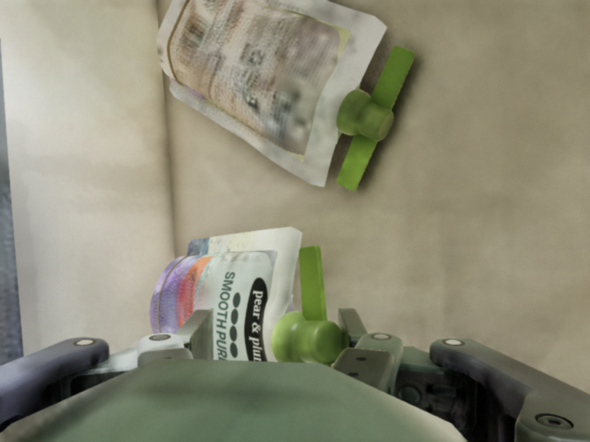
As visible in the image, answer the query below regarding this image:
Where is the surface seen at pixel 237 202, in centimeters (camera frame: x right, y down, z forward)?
(-3.3, -1.1, 27.7)

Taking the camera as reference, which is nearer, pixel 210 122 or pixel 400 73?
pixel 400 73

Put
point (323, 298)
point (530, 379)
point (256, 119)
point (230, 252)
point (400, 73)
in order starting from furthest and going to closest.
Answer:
1. point (256, 119)
2. point (230, 252)
3. point (400, 73)
4. point (323, 298)
5. point (530, 379)

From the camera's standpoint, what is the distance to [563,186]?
0.570 ft

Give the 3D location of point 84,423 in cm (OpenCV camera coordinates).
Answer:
(-1.6, 1.6, 3.8)

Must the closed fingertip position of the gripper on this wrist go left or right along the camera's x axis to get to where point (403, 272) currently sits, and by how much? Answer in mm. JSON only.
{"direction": "right", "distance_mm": 54}

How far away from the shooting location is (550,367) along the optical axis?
7.01 inches

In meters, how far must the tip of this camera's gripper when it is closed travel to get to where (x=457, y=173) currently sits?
0.097

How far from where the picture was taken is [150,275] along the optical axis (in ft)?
0.988

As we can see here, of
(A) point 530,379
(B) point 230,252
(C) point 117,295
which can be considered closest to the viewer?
(A) point 530,379

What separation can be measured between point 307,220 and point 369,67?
79 mm

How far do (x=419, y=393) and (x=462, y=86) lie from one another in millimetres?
126

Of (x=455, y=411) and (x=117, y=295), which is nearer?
(x=455, y=411)

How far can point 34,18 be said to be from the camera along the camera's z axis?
257 mm

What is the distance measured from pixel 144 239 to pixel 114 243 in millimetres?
20

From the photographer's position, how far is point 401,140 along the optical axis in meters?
0.213

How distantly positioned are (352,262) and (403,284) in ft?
0.091

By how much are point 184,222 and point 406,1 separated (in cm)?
18.0

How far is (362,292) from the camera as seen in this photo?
8.95 inches

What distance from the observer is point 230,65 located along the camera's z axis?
243 millimetres

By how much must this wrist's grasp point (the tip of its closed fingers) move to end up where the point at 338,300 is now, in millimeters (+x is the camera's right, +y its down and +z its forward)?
(28, -4, 55)

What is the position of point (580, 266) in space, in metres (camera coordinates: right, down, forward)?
(0.100, 0.016, 0.171)

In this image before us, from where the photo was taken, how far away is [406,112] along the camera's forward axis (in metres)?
0.211

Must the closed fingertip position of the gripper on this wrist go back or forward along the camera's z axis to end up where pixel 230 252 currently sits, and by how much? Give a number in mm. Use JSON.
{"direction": "forward", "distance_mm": 44}

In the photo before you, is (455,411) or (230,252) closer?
(455,411)

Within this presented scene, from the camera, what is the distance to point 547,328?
0.178m

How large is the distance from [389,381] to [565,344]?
105 mm
